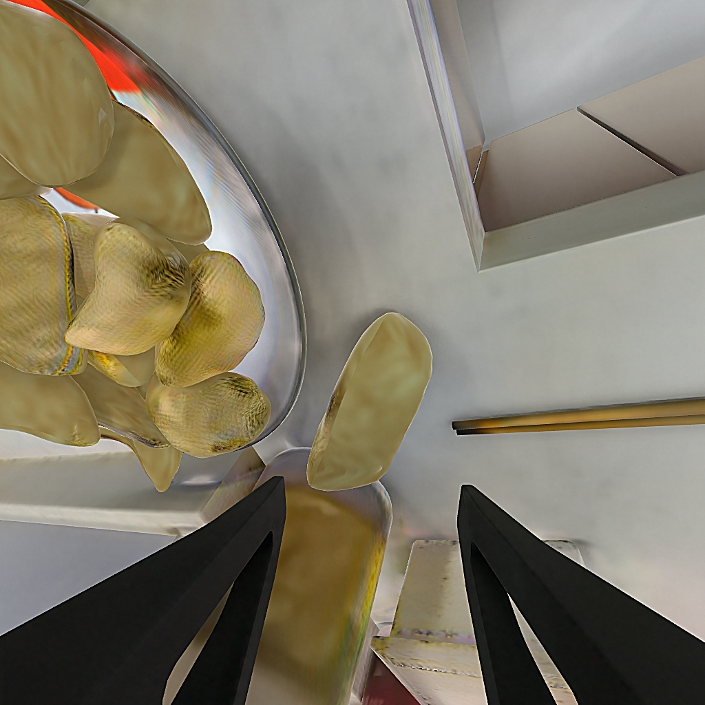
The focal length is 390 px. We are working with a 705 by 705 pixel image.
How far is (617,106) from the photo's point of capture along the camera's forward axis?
50.6 centimetres

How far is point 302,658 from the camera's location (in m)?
0.15

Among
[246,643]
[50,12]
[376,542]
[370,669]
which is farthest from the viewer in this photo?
[370,669]

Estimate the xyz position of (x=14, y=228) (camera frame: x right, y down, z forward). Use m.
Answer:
(-0.117, -0.043, 0.136)

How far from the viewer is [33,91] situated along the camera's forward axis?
3.68 inches

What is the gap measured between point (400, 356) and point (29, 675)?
11.6 cm

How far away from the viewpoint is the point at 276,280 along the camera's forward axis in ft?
0.49

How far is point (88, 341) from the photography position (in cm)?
14.0

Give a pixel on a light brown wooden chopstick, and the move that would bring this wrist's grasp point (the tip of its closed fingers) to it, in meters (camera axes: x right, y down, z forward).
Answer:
[699, 405], offset (0.122, -0.022, 0.032)

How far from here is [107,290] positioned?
0.12m

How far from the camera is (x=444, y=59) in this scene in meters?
0.40

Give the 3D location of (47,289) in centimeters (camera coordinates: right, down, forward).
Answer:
(-11.1, -2.3, 14.3)

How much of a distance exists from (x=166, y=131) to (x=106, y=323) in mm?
70

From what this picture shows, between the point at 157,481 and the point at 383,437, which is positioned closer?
the point at 383,437

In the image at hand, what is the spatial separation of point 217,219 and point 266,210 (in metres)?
0.04

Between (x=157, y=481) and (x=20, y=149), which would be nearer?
(x=20, y=149)

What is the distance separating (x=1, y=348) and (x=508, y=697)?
0.578 feet

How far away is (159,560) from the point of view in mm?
64
